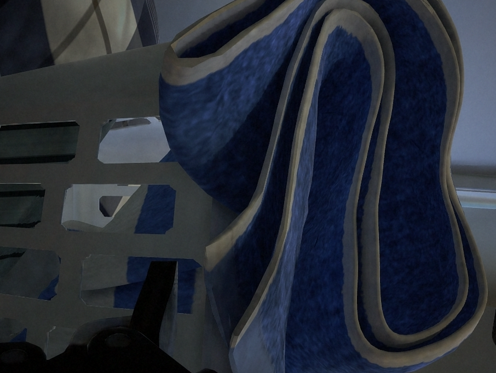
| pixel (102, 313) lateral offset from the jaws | left 8.5 cm |
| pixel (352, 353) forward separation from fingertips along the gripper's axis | 2.6 cm |
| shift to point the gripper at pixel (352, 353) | right 1.4 cm, then down 4.1 cm |
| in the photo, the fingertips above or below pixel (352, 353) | above |
